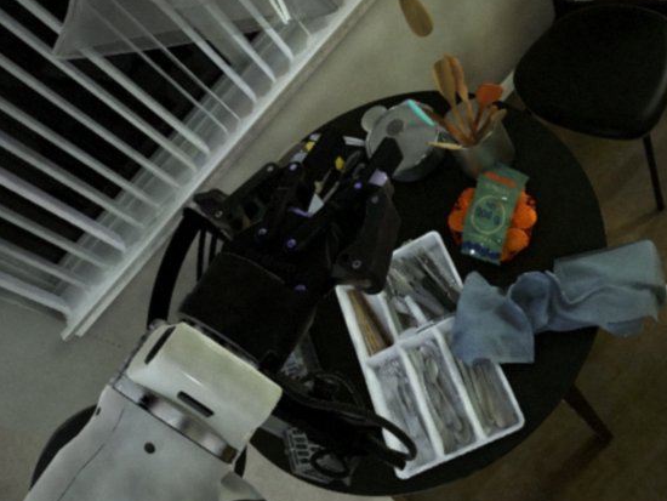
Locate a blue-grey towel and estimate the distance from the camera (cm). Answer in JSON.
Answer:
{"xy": [549, 303], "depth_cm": 142.4}

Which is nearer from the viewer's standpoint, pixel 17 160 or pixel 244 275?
pixel 244 275

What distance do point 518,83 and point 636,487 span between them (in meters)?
1.21

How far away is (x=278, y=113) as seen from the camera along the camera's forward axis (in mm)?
2015

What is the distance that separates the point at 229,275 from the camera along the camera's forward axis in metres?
0.40

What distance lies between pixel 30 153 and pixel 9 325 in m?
0.50

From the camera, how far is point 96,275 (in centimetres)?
199.8

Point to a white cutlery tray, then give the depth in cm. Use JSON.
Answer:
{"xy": [380, 402], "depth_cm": 153.8}

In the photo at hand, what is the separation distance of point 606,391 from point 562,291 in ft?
2.65

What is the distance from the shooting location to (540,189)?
1.59 m

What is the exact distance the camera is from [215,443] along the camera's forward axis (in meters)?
0.37

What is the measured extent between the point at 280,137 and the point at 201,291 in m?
1.71

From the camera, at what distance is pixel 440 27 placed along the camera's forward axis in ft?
7.31

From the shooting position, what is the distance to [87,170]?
1898 mm

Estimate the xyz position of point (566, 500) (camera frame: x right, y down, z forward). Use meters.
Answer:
(0.670, 0.717, 1.976)

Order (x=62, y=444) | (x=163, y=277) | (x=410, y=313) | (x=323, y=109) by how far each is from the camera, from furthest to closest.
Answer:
(x=323, y=109)
(x=163, y=277)
(x=410, y=313)
(x=62, y=444)

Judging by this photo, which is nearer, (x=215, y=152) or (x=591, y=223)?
(x=591, y=223)

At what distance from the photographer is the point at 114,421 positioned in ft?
1.21

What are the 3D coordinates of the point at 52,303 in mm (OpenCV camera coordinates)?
(-791, 150, 1923)

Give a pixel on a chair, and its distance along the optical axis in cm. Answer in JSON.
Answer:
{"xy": [573, 81], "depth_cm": 197.8}

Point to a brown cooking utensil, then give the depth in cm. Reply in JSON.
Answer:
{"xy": [461, 90], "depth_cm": 156.8}

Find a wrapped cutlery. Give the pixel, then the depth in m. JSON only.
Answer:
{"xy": [442, 277], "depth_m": 1.579}
